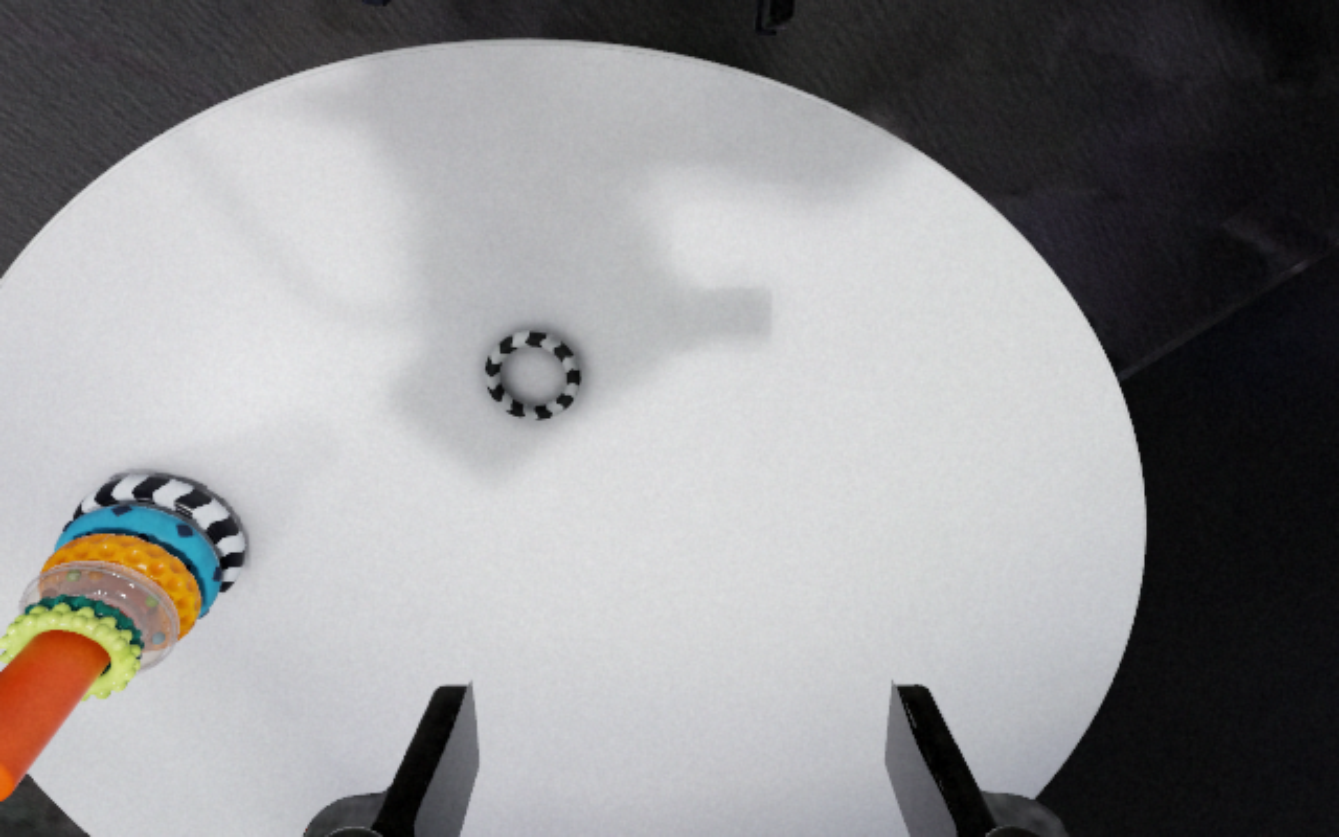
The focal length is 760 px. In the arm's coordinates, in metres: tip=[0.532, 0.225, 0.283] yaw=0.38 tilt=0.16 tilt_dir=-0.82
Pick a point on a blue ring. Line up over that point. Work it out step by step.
Blue ring: pixel (168, 528)
Where the gripper would land: (642, 273)
Error right in the image ≈ -0.299 m
Error up in the image ≈ -0.145 m
Image right, in the arm's axes = (cos(yaw), sin(yaw)) = (cos(0.38), sin(0.38)) = (0.929, 0.371)
Image up, in the arm's axes = (-sin(yaw), cos(yaw)) = (-0.371, 0.929)
Move = error right × image right + error up × image up = -0.299 × (0.929, 0.371) + (-0.145) × (-0.371, 0.929) = (-0.224, -0.246) m
Goal = tip + move = (0.532, 0.225) + (-0.224, -0.246) = (0.308, -0.021) m
Length of the move = √((-0.224)² + (-0.246)²) = 0.333 m
Lined up already (within 0.02 m)? 0.333 ≥ 0.02, so no
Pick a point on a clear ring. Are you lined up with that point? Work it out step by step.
Clear ring: pixel (118, 578)
Where the gripper would land: (642, 273)
Error right in the image ≈ -0.304 m
Error up in the image ≈ -0.148 m
Image right, in the arm's axes = (cos(yaw), sin(yaw)) = (cos(0.38), sin(0.38)) = (0.929, 0.371)
Image up, in the arm's axes = (-sin(yaw), cos(yaw)) = (-0.371, 0.929)
Move = error right × image right + error up × image up = -0.304 × (0.929, 0.371) + (-0.148) × (-0.371, 0.929) = (-0.228, -0.250) m
Goal = tip + move = (0.532, 0.225) + (-0.228, -0.250) = (0.304, -0.025) m
Length of the move = √((-0.228)² + (-0.250)²) = 0.338 m
Lined up (within 0.02 m)? 0.338 ≥ 0.02, so no
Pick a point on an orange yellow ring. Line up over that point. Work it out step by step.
Orange yellow ring: pixel (162, 576)
Where the gripper would land: (642, 273)
Error right in the image ≈ -0.293 m
Error up in the image ≈ -0.160 m
Image right, in the arm's axes = (cos(yaw), sin(yaw)) = (cos(0.38), sin(0.38)) = (0.929, 0.371)
Image up, in the arm's axes = (-sin(yaw), cos(yaw)) = (-0.371, 0.929)
Move = error right × image right + error up × image up = -0.293 × (0.929, 0.371) + (-0.160) × (-0.371, 0.929) = (-0.213, -0.257) m
Goal = tip + move = (0.532, 0.225) + (-0.213, -0.257) = (0.319, -0.032) m
Length of the move = √((-0.213)² + (-0.257)²) = 0.334 m
Lined up already (within 0.02 m)? 0.334 ≥ 0.02, so no
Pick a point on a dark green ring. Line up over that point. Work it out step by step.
Dark green ring: pixel (120, 618)
Where the gripper would land: (642, 273)
Error right in the image ≈ -0.302 m
Error up in the image ≈ -0.166 m
Image right, in the arm's axes = (cos(yaw), sin(yaw)) = (cos(0.38), sin(0.38)) = (0.929, 0.371)
Image up, in the arm's axes = (-sin(yaw), cos(yaw)) = (-0.371, 0.929)
Move = error right × image right + error up × image up = -0.302 × (0.929, 0.371) + (-0.166) × (-0.371, 0.929) = (-0.219, -0.266) m
Goal = tip + move = (0.532, 0.225) + (-0.219, -0.266) = (0.313, -0.041) m
Length of the move = √((-0.219)² + (-0.266)²) = 0.345 m
Lined up already (within 0.02 m)? 0.345 ≥ 0.02, so no
